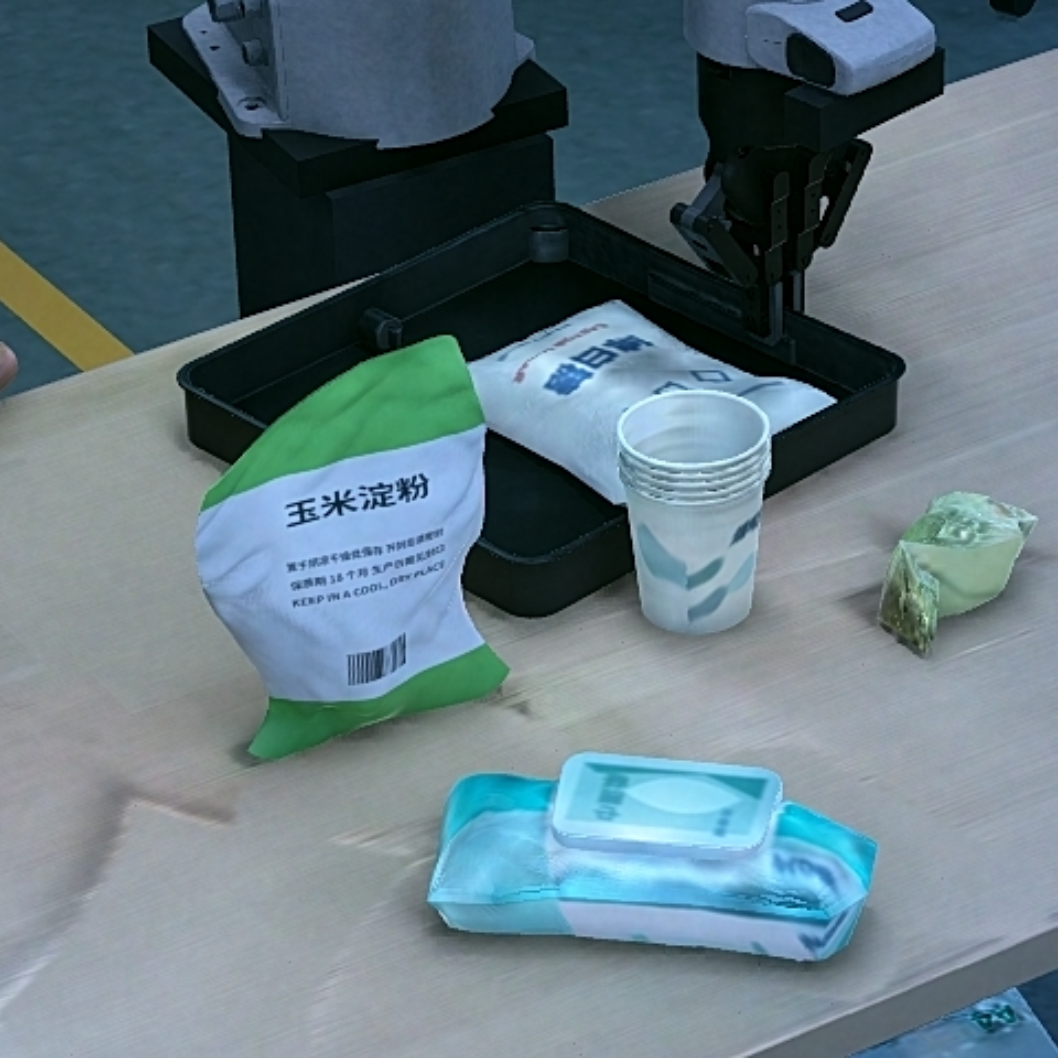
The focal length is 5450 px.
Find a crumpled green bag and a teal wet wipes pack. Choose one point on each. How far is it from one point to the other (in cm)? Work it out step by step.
Crumpled green bag: at (977, 527), depth ≈ 262.8 cm
Teal wet wipes pack: at (611, 843), depth ≈ 240.1 cm
Gap in the image plane ≈ 23.4 cm
Depth gap = 262.8 − 240.1 = 22.7 cm
Straight-line distance = √(gap in the image plane² + depth gap²) = √(23.4² + 22.7²) = 32.6 cm
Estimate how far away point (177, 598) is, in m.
2.688
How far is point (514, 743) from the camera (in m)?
2.561
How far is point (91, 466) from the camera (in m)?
2.802
